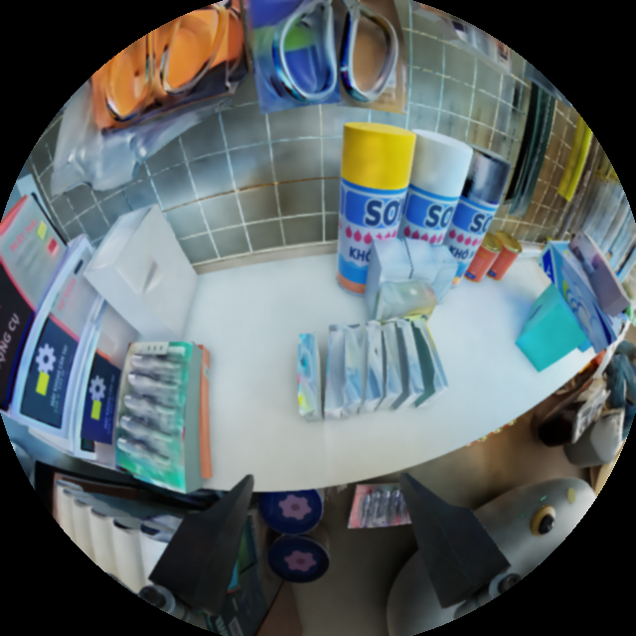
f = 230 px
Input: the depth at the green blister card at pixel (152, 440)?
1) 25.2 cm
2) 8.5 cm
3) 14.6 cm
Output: 3)
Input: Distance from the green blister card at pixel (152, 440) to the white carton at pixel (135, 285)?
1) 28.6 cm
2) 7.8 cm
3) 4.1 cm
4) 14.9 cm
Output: 4)
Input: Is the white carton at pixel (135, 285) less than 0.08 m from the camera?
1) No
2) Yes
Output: 1)
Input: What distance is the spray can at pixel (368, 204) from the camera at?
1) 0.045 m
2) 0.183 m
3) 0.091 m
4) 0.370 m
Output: 2)
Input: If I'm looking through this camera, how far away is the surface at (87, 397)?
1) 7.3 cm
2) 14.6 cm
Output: 2)
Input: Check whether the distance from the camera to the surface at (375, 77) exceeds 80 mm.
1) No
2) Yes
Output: 2)
